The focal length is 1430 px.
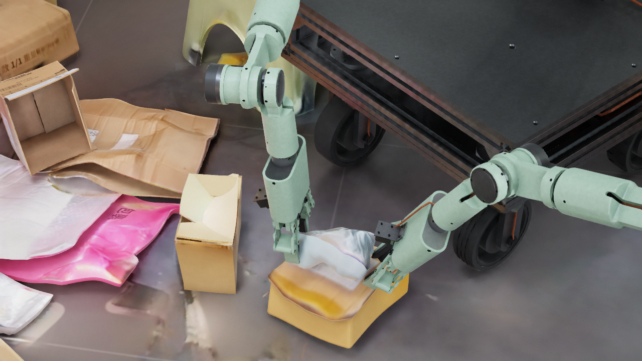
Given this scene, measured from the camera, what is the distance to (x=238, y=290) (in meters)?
2.35

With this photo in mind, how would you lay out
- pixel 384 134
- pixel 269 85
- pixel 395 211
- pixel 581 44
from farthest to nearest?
pixel 384 134 > pixel 395 211 > pixel 581 44 > pixel 269 85

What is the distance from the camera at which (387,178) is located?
8.440ft

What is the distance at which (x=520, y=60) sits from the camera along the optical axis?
2.23m

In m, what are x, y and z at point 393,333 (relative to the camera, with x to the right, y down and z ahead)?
(0.117, 0.244, 2.284)

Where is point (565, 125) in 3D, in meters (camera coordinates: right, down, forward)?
(0.369, -0.083, 2.161)

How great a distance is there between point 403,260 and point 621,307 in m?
0.47

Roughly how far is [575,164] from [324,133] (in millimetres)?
473

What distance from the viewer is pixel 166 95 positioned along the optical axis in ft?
8.98

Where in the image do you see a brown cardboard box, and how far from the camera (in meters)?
[48, 116], 2.563 meters

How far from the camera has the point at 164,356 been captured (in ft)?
7.32

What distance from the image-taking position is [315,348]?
2253 millimetres

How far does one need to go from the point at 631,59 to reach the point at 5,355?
1056 millimetres

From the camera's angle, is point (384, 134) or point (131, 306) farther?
point (384, 134)

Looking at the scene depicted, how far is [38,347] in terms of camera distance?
88.05 inches

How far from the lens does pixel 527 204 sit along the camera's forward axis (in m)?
2.35

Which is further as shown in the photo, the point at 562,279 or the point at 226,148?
the point at 226,148

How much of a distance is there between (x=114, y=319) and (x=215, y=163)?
418 millimetres

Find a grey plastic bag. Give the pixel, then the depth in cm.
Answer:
[354, 257], 214.2 cm
